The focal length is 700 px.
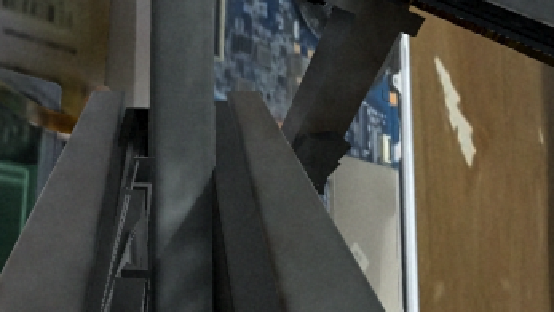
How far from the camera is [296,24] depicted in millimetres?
256

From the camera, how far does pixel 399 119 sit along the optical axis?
0.958ft

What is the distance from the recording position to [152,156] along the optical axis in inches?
2.42

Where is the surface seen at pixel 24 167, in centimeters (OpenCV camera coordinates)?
(-6.5, 0.3, 17.1)

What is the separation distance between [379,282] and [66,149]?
21.3 centimetres

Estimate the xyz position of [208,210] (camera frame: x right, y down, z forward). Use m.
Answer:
(-0.006, 0.005, 0.061)

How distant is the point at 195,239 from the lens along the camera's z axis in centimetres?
6.1

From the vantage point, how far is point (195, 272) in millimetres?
60

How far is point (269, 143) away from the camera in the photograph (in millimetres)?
67

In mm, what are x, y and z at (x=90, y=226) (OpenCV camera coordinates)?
(-14, 5, 50)

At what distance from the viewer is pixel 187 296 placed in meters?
0.059

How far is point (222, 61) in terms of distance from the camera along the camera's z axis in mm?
226

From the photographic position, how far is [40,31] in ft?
0.601
